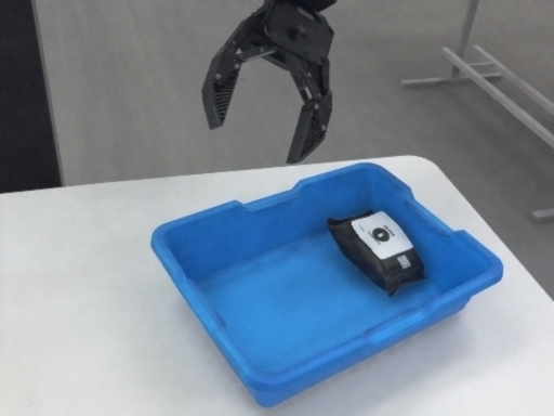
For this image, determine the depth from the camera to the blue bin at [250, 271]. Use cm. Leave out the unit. 74.2
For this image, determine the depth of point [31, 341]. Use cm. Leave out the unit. 63.9
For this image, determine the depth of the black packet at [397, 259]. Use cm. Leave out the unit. 72.9
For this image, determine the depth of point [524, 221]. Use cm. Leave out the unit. 212.2
